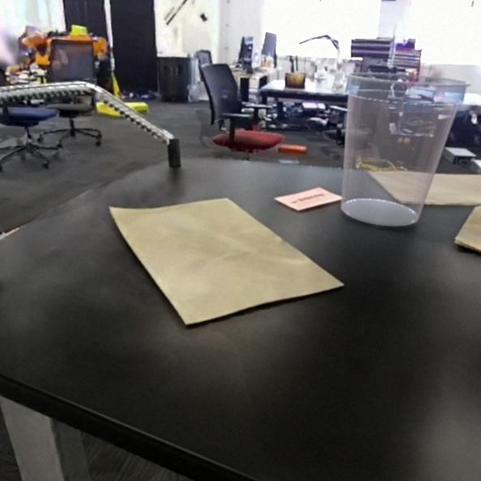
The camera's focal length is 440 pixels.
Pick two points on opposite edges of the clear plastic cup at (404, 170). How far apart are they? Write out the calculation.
True span ≈ 13.6 cm
Endpoints: (402, 228), (408, 74)
Span in pixels = sqrt((408 - 402)^2 + (228 - 74)^2) = 154 px
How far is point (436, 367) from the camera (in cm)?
20.9
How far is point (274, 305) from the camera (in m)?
0.25
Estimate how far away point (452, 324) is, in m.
0.24
